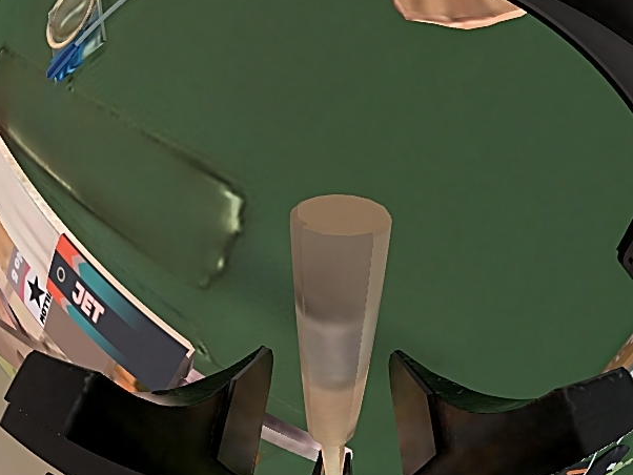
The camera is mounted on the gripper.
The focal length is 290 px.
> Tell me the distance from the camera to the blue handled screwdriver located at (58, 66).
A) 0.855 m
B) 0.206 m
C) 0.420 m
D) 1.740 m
B)
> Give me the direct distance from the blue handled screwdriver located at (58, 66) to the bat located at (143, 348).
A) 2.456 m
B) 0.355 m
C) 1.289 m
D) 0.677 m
B)
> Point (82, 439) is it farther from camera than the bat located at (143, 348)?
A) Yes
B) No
B)
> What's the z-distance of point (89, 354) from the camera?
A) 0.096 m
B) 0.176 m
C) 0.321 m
C)
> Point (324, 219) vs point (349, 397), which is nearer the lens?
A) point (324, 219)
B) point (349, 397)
A)
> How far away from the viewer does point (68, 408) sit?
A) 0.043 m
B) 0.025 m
B)
